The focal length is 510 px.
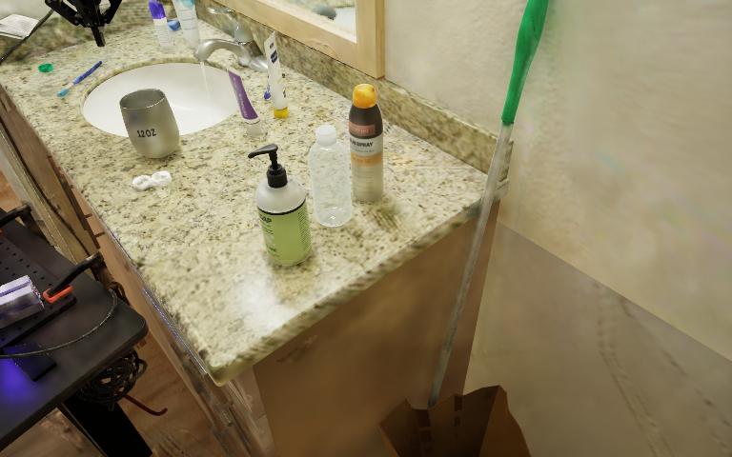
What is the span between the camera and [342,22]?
1.03 m

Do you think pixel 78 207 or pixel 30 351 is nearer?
pixel 30 351

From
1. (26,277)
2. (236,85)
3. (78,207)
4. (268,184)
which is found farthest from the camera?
(78,207)

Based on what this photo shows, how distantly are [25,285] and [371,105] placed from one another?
62.0cm

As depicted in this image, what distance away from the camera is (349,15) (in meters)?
1.00

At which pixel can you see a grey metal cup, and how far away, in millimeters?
(154,123), 898 millimeters

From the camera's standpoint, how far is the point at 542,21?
2.196 ft

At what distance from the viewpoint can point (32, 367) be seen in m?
0.75

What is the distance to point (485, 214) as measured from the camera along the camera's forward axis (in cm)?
83.9

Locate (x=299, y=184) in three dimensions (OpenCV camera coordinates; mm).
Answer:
(-89, -59, 683)

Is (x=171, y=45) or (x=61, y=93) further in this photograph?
(x=171, y=45)

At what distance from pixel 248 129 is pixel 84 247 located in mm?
988

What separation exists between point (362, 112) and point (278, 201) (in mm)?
187

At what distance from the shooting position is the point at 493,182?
0.81 metres

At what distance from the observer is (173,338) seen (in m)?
1.11

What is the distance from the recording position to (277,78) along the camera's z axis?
1000 mm

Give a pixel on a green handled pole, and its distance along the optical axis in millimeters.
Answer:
(532, 25), 669 millimeters

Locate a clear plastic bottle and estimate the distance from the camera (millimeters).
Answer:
(333, 169), 720 millimeters

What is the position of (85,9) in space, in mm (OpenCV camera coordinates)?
(-491, -383, 892)

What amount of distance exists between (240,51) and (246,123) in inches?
12.58

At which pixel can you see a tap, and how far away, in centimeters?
(251,59), 123.6 centimeters
